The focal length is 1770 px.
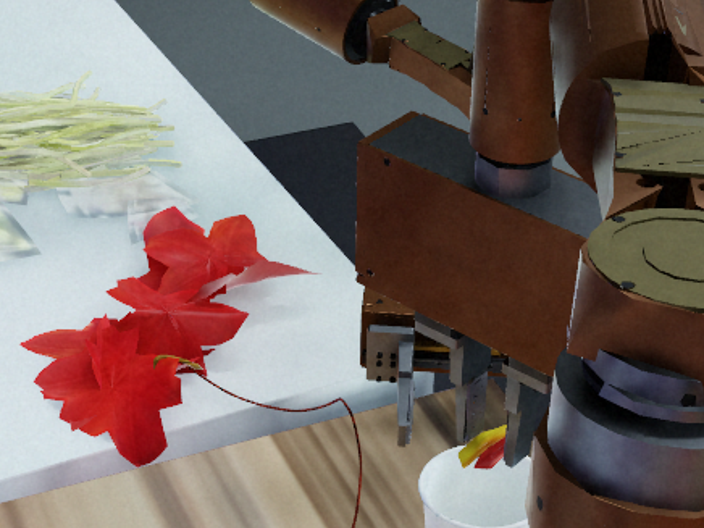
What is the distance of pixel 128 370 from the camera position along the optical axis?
3.703ft

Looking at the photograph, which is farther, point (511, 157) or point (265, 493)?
point (265, 493)

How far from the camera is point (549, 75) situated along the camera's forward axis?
0.783m

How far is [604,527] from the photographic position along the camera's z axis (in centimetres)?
46.6

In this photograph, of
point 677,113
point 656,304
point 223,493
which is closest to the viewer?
point 656,304

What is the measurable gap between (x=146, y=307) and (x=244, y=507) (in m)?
0.180

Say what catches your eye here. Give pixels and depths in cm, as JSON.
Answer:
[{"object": "red-yellow scrap", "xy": [490, 454], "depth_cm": 91.2}]

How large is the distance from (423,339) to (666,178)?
0.503m

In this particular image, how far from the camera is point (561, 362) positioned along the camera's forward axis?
19.13 inches

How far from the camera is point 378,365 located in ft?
3.404

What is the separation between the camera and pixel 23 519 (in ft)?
3.419

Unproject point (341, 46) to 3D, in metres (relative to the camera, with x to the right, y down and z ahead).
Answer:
(-0.007, -0.151, 1.235)

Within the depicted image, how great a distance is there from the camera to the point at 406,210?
33.86 inches

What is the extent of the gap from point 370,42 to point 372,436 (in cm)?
28.4

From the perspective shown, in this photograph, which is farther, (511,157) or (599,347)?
(511,157)

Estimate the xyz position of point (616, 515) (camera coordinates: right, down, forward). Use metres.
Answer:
(0.069, 0.066, 0.463)

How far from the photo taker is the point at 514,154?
0.803m

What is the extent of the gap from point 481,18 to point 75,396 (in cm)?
46.0
